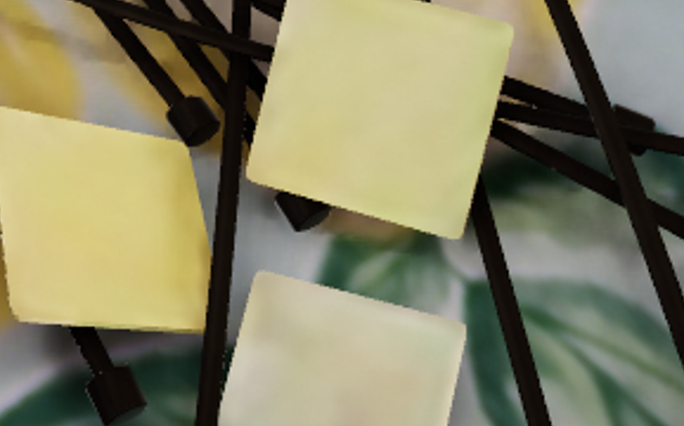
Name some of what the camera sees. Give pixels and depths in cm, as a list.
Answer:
- thin yellow square [114,261]: 12.2 cm

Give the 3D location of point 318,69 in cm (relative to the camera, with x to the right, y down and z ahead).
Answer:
(-0.3, -1.6, 13.1)

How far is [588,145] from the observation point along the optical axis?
0.470ft

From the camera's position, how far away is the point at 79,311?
11.6cm

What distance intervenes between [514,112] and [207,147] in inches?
1.36

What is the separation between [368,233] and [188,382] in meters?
0.027

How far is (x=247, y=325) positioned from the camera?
0.125 meters

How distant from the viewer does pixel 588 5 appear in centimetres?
15.4

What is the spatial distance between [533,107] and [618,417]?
34mm

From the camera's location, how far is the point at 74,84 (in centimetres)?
14.2

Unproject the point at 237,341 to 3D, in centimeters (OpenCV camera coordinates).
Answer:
(-1.1, 1.3, 12.4)

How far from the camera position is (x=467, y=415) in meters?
0.124

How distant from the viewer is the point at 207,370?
0.393 feet

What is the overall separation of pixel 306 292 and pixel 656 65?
2.13 inches

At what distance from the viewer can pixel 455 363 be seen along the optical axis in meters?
0.122
